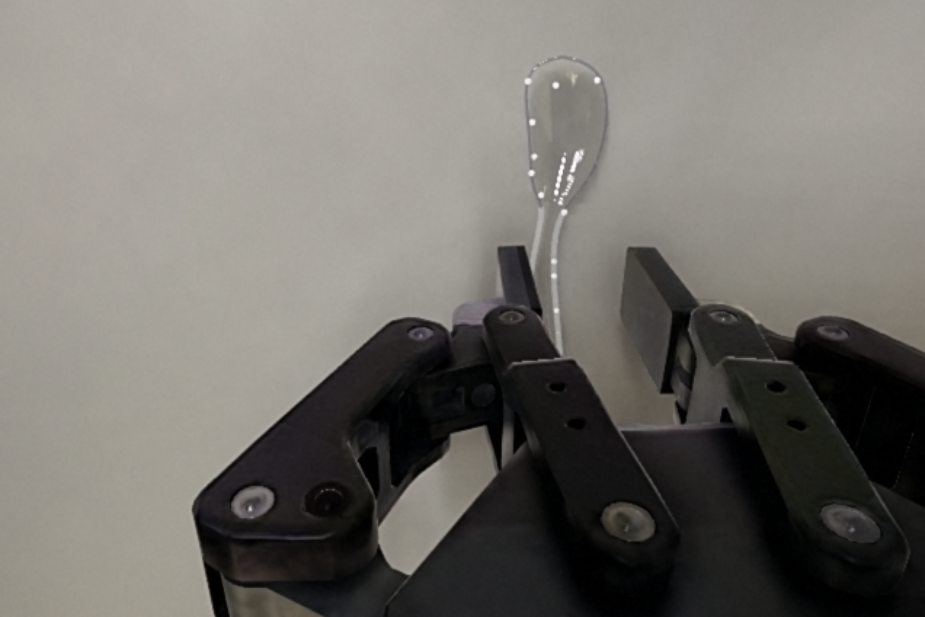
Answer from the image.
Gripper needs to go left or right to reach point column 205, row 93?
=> left
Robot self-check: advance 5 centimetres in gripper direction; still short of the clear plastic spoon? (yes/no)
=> No
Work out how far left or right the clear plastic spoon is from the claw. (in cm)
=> 0.3 left
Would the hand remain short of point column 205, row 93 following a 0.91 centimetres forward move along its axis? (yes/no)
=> Yes
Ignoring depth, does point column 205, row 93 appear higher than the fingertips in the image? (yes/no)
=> Yes
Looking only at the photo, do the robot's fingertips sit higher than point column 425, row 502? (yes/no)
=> Yes
